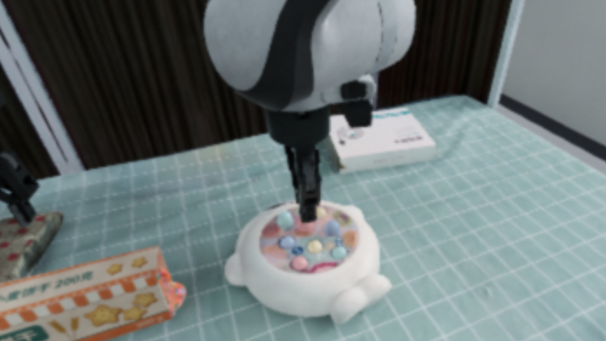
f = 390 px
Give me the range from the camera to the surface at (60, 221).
26.5 inches
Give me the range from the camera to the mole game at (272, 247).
21.2 inches
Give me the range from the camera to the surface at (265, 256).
20.7 inches
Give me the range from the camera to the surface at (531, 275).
19.9 inches
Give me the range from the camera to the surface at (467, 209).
25.1 inches
